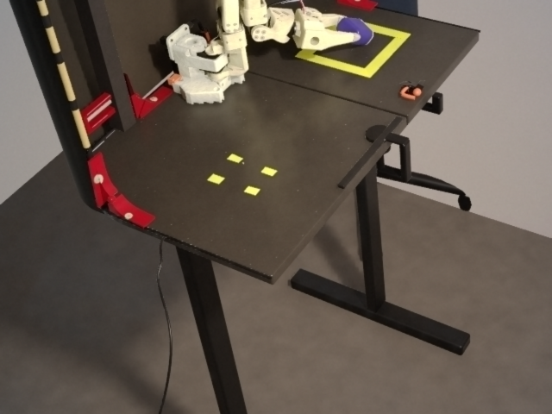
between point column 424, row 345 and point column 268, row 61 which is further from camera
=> point column 424, row 345
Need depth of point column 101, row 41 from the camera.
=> approximately 1.43 m
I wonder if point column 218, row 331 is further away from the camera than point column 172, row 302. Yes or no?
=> no
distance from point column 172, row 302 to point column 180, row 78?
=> approximately 0.80 m
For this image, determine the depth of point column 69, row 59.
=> approximately 1.48 m
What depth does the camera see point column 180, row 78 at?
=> approximately 1.59 m
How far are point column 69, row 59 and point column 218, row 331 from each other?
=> approximately 0.48 m
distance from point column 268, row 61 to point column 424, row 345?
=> approximately 0.77 m
